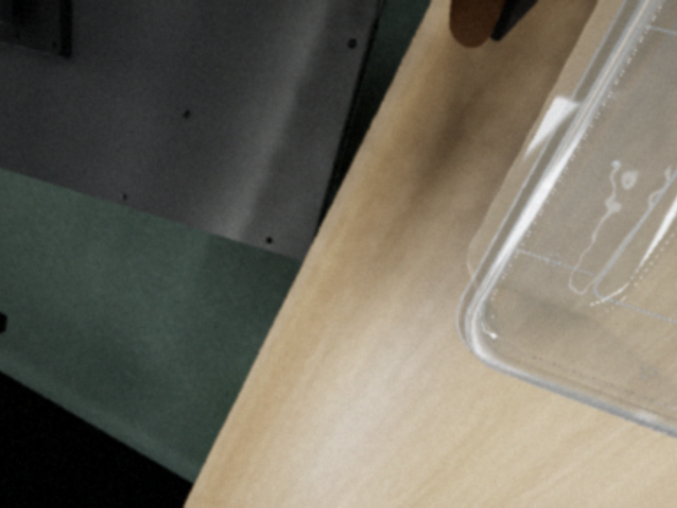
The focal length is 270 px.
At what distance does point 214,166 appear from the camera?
1.157 feet

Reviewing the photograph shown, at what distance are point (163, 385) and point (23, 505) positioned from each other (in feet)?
1.591

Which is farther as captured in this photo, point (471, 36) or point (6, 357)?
point (6, 357)

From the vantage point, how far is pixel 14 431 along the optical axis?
82.5 centimetres

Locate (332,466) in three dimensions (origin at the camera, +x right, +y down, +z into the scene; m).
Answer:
(-0.009, 0.157, 0.201)

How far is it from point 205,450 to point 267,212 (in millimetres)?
1175

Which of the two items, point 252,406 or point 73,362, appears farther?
point 73,362

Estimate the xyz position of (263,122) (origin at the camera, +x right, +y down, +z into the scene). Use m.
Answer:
(-0.103, -0.169, 0.336)

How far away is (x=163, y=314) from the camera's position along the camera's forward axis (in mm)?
878

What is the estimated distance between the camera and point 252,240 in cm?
37.7

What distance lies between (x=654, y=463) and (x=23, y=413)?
1657 mm

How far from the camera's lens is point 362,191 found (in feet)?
0.492

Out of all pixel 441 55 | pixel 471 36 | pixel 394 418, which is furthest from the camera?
pixel 394 418

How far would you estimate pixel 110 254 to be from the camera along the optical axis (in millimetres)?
830

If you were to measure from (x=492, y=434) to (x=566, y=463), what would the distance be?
4.4 cm

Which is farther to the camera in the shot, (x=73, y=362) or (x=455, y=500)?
(x=73, y=362)

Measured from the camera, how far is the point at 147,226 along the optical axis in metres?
0.797

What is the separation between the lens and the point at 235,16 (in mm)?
307

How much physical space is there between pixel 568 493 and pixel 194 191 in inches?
18.02

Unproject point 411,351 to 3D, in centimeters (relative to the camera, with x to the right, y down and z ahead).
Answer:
(4.1, 5.9, 17.3)

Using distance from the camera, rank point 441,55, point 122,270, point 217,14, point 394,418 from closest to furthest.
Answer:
1. point 441,55
2. point 394,418
3. point 217,14
4. point 122,270

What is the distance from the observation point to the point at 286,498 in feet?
0.699

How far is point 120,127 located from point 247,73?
0.671 ft
